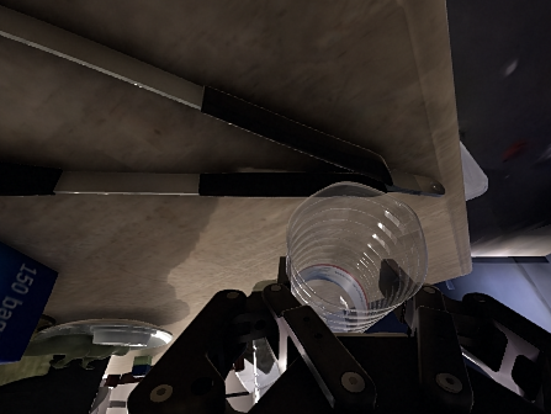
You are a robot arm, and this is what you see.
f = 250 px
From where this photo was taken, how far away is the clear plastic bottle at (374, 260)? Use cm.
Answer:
Relative to the camera, the clear plastic bottle at (374, 260) sits at a depth of 9.4 centimetres.
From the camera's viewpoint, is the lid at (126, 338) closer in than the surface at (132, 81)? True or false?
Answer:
false
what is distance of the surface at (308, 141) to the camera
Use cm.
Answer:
In camera coordinates, the surface at (308, 141) has a depth of 13.9 centimetres.
